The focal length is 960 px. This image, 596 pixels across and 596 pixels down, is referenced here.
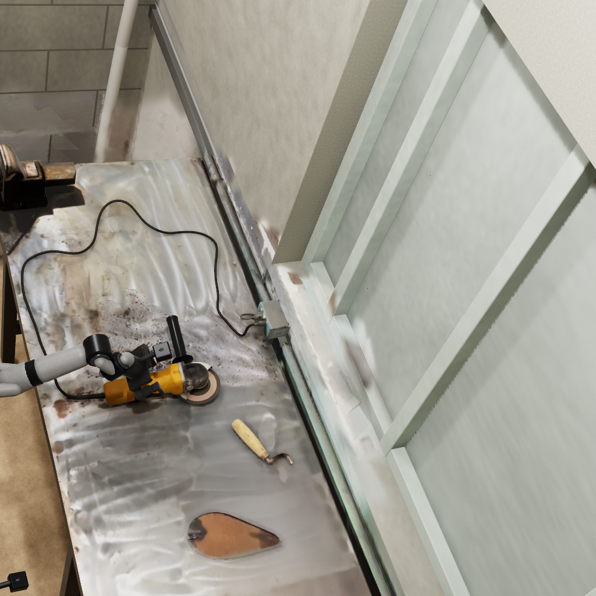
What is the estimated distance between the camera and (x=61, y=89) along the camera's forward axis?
3668mm

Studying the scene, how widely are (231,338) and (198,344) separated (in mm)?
101

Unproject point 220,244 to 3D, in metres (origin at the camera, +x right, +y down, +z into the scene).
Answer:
(-0.238, -0.166, 2.944)

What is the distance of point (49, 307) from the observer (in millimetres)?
2644

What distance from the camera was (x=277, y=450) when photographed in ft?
8.387

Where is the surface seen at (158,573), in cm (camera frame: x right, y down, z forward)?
(-33.2, 65.5, 226.9)

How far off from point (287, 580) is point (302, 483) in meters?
0.269

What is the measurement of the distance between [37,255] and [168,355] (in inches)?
23.67

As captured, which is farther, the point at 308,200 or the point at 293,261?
the point at 293,261

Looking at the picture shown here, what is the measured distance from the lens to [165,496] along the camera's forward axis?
7.848 ft

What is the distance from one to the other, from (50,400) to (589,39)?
1619 mm

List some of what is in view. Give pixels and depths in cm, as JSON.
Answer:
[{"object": "yellow angle grinder", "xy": [201, 378], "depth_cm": 253.1}, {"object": "black power cord", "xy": [199, 233], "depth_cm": 293.9}, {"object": "bench vice", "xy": [32, 192], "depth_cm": 281.2}, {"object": "orange-brown teardrop plate", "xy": [225, 543], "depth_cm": 235.5}, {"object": "electrical outlet box", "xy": [273, 325], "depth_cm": 267.8}]

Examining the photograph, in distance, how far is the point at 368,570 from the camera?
2.364m

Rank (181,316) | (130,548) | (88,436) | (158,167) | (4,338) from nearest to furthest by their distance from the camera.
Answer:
1. (130,548)
2. (88,436)
3. (181,316)
4. (158,167)
5. (4,338)

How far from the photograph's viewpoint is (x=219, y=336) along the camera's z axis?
273.2 cm

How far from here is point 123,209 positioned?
2.926 metres

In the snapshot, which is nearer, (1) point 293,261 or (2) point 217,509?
(2) point 217,509

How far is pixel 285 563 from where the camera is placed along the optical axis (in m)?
2.368
